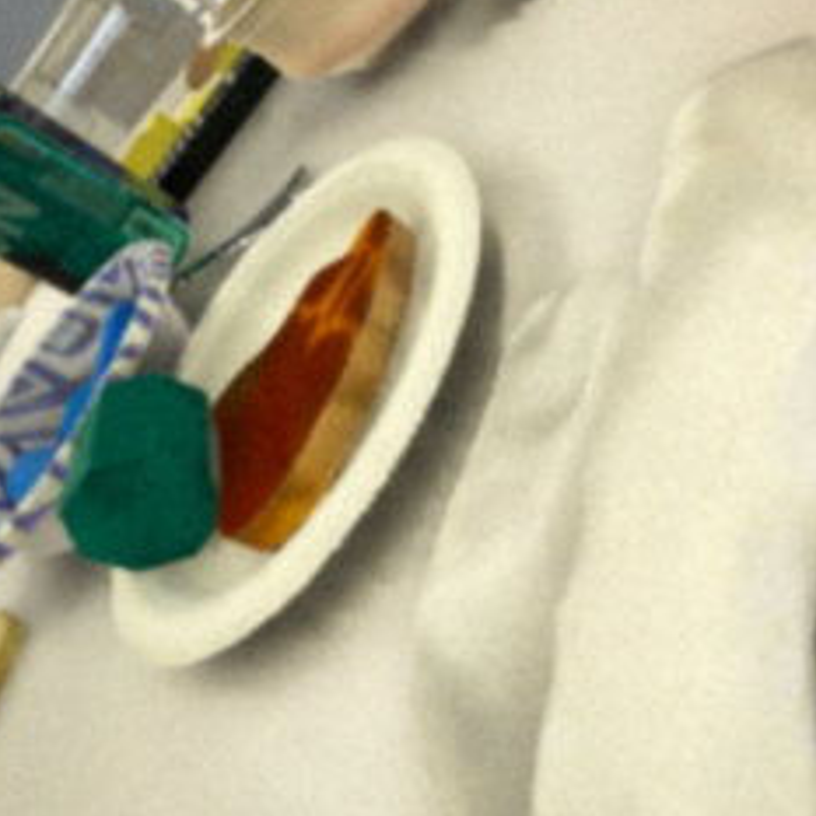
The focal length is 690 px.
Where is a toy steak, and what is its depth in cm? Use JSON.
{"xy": [313, 383], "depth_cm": 16.7}
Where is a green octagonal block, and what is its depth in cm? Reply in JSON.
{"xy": [131, 453], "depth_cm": 16.9}
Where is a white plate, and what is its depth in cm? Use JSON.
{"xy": [250, 302], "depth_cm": 24.3}
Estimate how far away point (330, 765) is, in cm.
12.2
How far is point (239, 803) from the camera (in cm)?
13.3
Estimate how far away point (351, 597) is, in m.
0.140
